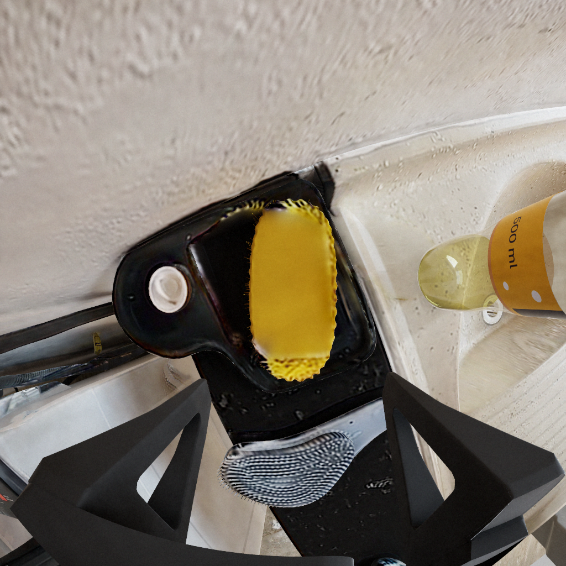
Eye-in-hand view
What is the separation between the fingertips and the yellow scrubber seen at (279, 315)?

About 73mm.

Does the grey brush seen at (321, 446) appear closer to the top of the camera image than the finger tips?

No.

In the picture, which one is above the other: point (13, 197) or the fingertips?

Point (13, 197).

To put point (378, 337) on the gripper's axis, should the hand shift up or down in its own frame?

Down.

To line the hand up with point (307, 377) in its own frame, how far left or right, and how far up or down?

8mm to the right, then 45mm down.

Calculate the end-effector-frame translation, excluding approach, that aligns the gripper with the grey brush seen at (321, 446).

22mm to the right, then 106mm down.

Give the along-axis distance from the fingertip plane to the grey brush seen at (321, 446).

About 43mm.

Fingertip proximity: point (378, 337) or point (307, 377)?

Point (307, 377).

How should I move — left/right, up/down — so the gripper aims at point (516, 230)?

104mm to the right, then 68mm up.

